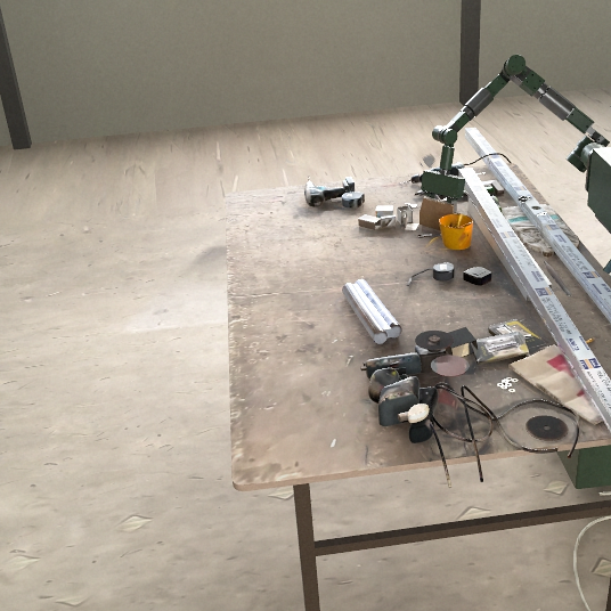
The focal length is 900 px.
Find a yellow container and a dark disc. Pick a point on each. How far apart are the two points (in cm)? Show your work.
Yellow container: at (456, 236), depth ≈ 307.9 cm
Dark disc: at (532, 430), depth ≈ 220.9 cm
Offset in the image plane ≈ 56.9 cm
Depth offset = 307.9 - 220.9 = 87.0 cm
Total distance = sqrt(offset in the image plane^2 + depth offset^2) = sqrt(56.9^2 + 87.0^2) = 104.0 cm
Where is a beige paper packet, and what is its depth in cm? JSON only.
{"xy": [545, 374], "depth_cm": 239.9}
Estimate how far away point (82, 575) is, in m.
3.01
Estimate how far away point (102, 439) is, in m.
3.65
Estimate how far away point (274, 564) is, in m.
3.02
